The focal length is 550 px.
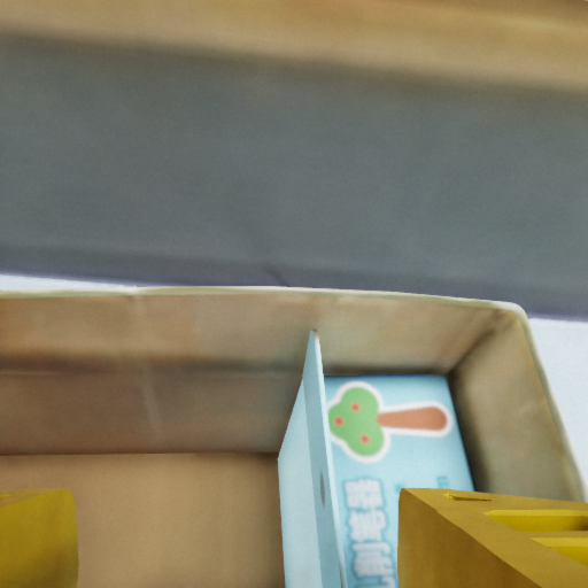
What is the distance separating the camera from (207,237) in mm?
177

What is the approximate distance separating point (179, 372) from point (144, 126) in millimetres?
66

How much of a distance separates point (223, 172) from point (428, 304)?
7.9 centimetres

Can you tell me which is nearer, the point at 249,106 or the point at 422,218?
the point at 249,106

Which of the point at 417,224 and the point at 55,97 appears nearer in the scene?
the point at 55,97

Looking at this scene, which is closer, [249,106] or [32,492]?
[32,492]

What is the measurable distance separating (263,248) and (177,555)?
9.4 centimetres

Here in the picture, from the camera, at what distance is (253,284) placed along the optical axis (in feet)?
0.649

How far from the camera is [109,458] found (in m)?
0.159

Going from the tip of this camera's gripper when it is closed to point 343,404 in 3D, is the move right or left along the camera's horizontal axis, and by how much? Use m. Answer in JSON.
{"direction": "right", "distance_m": 0.018}

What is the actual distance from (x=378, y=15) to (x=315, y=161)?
0.042m

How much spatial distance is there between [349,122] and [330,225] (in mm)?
39

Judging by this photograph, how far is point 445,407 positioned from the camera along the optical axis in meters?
0.119

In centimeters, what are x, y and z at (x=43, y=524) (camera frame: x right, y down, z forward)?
(-2.9, 2.6, 6.3)

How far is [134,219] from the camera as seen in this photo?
0.559 ft

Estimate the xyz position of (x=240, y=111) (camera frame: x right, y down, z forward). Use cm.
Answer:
(-1.3, -4.6, 13.7)

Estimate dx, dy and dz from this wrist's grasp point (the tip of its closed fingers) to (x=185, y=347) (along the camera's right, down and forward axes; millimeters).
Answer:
(-14, -20, 35)

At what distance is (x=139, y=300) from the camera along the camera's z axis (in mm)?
93

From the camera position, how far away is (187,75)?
0.129 m

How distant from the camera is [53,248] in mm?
183

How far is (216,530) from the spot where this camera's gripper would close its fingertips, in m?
0.088

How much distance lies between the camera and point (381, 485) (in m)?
0.108

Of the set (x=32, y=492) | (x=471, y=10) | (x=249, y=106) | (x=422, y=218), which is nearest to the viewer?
(x=32, y=492)

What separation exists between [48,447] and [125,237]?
0.067 m

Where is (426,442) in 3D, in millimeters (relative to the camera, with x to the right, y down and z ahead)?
(28, 31, 114)

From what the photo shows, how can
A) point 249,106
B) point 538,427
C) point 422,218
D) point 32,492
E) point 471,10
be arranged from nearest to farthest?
1. point 32,492
2. point 538,427
3. point 471,10
4. point 249,106
5. point 422,218

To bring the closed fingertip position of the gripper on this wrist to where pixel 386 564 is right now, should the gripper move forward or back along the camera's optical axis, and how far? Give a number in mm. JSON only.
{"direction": "forward", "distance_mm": 27}
